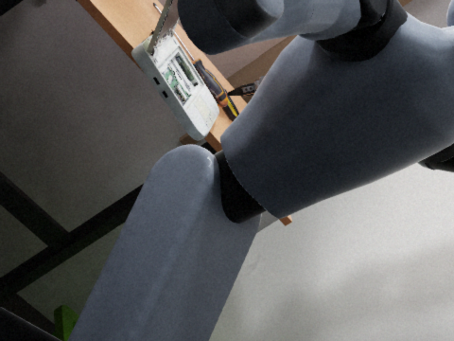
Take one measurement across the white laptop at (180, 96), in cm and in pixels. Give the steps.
True span ~ 21.2 cm
Opposite edges: (152, 30), (200, 140)
Span in the image = sqrt((200 - 152)**2 + (140 - 30)**2) = 120 px
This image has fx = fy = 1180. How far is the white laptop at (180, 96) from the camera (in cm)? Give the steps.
Depth = focal length * true span / span in the image = 1180 * 21.2 / 120 = 208.5 cm
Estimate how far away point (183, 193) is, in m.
1.88
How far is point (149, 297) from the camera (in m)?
1.81
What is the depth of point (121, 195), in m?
2.87
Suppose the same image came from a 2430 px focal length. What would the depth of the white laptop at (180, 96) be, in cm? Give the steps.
Depth = focal length * true span / span in the image = 2430 * 21.2 / 120 = 429.3 cm
